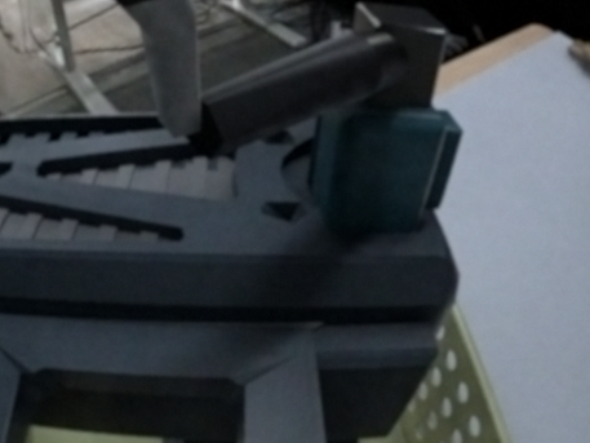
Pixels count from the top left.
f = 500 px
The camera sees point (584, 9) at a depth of 1.174 meters.
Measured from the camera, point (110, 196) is 0.051 meters away.
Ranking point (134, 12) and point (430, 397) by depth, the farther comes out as point (430, 397).
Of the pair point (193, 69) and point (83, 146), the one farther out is point (83, 146).
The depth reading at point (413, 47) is 0.040 meters.
